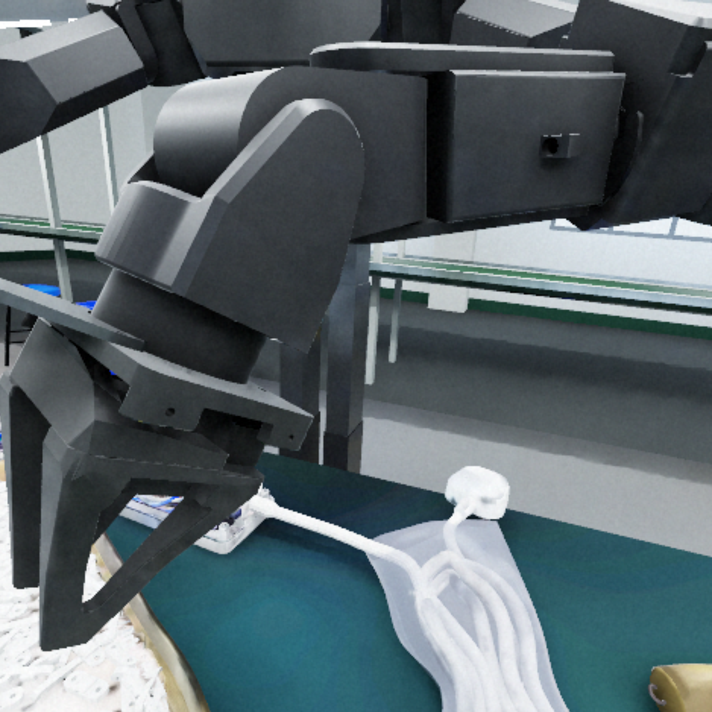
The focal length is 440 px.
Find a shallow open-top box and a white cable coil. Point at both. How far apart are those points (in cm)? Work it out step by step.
Shallow open-top box: at (170, 652), depth ~ 20.9 cm
White cable coil: at (495, 656), depth ~ 22.4 cm
Difference across the image ~ 15.9 cm
Depth difference = 22.4 - 20.9 = 1.5 cm
Distance = sqrt(difference across the image**2 + depth difference**2) = sqrt(15.9**2 + 1.5**2) = 16.0 cm
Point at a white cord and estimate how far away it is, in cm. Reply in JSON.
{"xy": [378, 548], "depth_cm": 29.4}
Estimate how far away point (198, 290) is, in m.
0.124
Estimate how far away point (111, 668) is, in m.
0.208
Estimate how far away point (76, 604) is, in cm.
14.0
